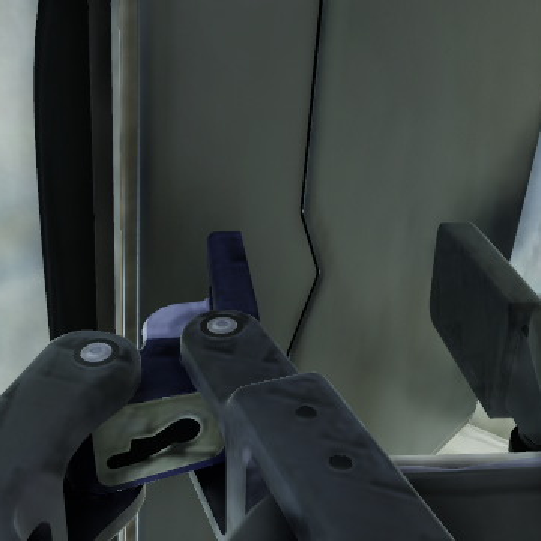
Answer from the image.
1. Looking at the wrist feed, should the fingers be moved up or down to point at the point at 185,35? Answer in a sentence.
For the fingers to point right at the point at 185,35, the wrist-cam view says move up.
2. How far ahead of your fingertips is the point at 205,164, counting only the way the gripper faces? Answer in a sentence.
The along-axis distance from the fingertips to the point at 205,164 works out to 19 mm.
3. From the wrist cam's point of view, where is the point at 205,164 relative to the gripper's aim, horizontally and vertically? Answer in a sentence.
In the wrist camera view, aligning the jaws with the point at 205,164 takes a move of 26 mm to the left and 17 mm up.
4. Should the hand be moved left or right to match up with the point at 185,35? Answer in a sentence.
Measured against the claw, the point at 185,35 lies left.
